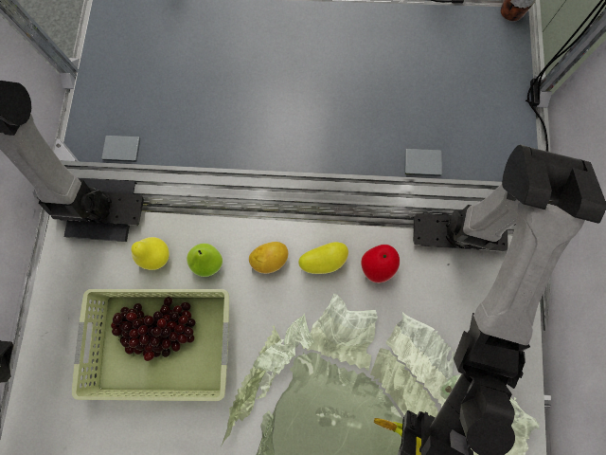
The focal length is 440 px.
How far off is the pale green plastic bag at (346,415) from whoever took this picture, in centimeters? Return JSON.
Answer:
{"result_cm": 89.8}
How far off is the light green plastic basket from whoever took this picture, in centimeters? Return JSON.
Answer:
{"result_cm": 92.9}
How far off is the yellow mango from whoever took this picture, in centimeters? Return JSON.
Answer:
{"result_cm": 91.6}
